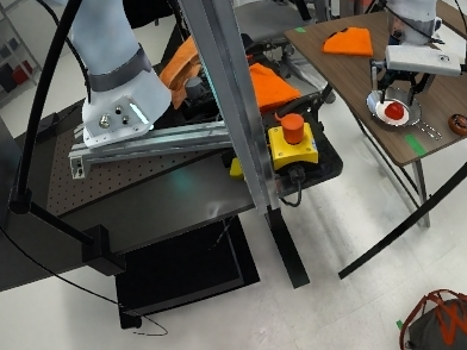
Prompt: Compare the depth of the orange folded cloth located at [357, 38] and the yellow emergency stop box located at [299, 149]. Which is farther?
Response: orange folded cloth

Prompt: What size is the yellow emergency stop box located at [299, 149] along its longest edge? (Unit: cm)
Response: 11.3

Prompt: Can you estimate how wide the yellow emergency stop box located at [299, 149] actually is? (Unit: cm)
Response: 7.6

